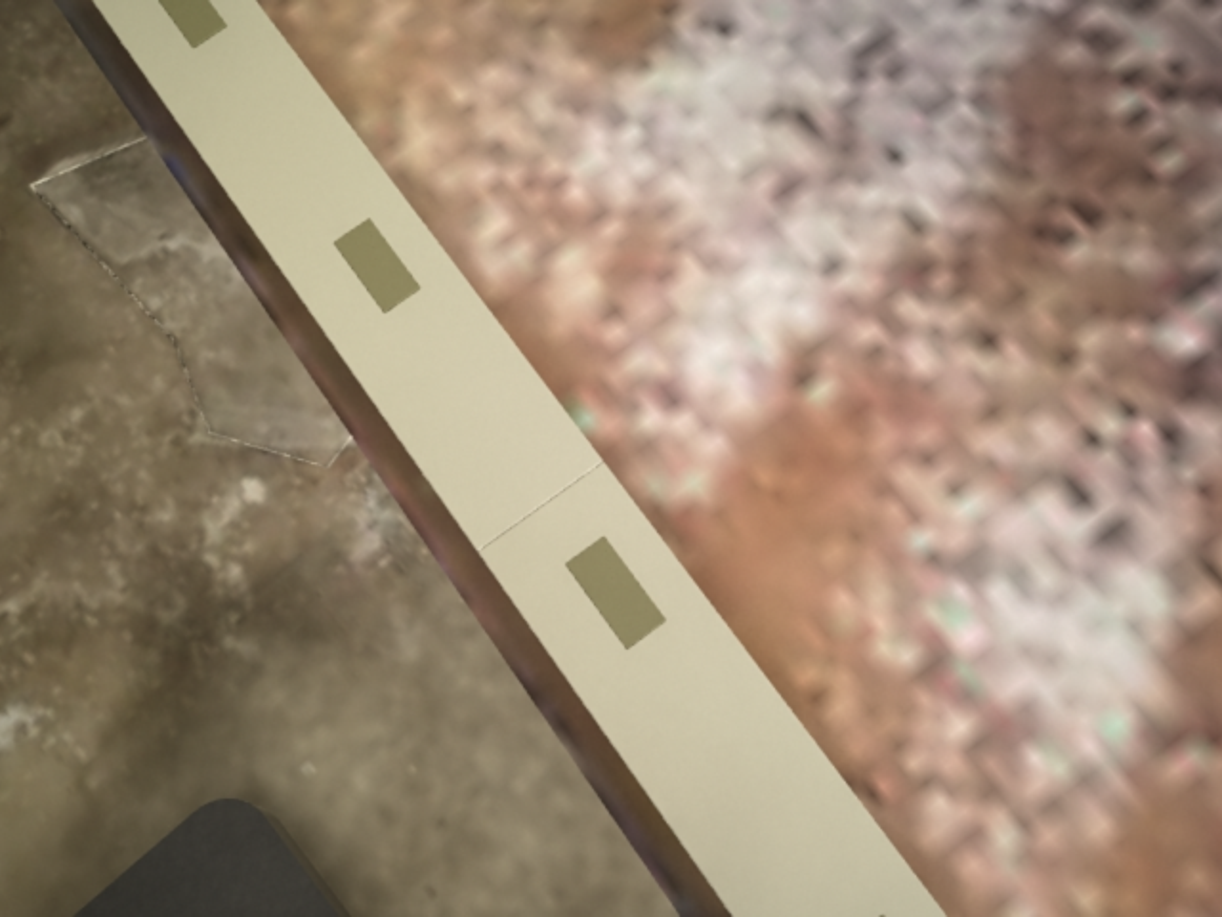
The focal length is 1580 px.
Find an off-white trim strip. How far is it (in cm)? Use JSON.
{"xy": [619, 616], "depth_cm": 12.8}
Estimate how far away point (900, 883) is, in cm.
11.9
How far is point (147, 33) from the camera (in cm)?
15.5
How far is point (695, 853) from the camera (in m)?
0.122
